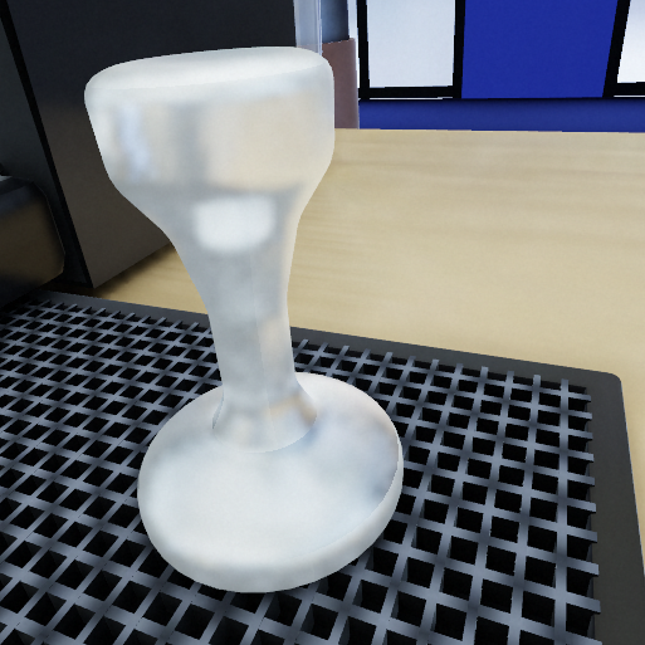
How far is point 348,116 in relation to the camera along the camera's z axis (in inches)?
35.29

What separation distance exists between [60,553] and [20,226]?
0.114m

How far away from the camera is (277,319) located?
0.086 m

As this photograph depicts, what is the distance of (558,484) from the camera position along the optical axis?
0.102 meters

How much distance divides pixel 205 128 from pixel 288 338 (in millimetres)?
41

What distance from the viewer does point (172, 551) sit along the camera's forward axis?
3.51 inches

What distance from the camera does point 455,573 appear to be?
9.0 centimetres

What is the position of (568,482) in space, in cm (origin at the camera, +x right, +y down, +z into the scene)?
(4.7, 3.0, 10.3)

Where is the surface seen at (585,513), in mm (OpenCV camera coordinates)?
(47, 34, 98)

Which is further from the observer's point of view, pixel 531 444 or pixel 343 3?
pixel 343 3

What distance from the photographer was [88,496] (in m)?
0.110

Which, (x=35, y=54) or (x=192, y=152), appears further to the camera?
(x=35, y=54)

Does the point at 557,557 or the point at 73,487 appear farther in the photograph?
the point at 73,487

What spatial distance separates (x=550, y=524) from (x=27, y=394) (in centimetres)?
12.5

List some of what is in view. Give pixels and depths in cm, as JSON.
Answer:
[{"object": "coffee tamper", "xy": [248, 179], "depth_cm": 6.3}]

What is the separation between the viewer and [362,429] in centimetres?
10.3

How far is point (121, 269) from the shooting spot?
20.8cm

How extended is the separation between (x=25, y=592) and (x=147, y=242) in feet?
0.487
